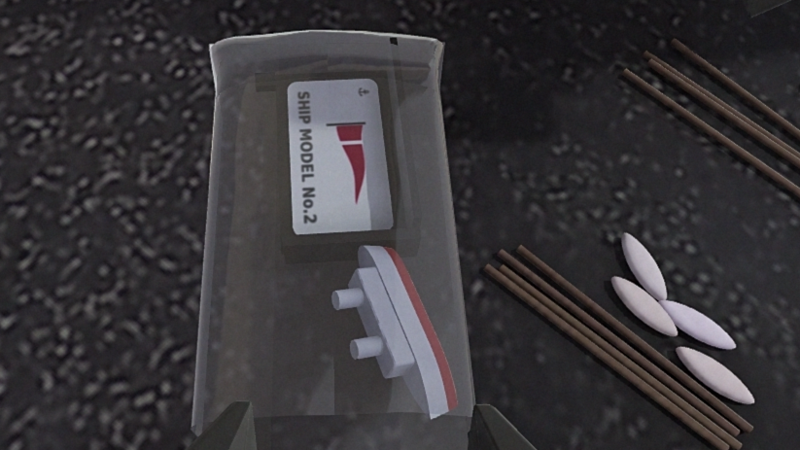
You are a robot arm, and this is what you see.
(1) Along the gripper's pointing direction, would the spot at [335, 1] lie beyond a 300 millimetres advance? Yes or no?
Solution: no
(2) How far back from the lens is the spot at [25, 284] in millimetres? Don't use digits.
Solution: one hundred sixty-two millimetres
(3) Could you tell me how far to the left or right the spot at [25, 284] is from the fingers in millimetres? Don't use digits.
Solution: left by eighty-seven millimetres
